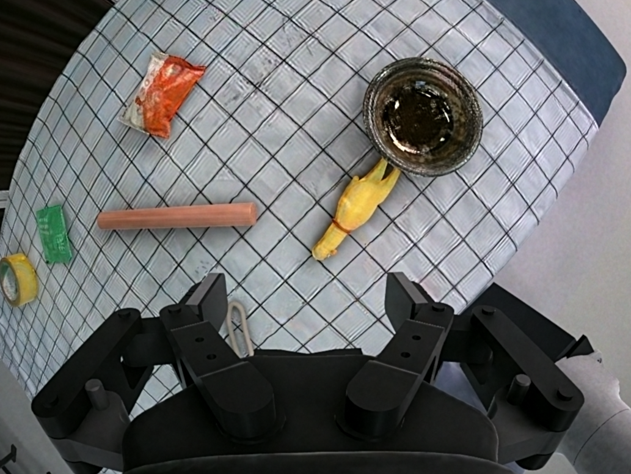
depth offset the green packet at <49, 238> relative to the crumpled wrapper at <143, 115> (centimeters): 6
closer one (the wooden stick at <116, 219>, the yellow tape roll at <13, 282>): wooden stick
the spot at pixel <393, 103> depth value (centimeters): 33
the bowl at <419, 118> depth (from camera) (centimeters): 33
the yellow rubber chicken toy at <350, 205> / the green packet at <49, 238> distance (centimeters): 49
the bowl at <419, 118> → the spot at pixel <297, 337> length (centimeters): 31
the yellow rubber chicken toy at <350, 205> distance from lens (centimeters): 33
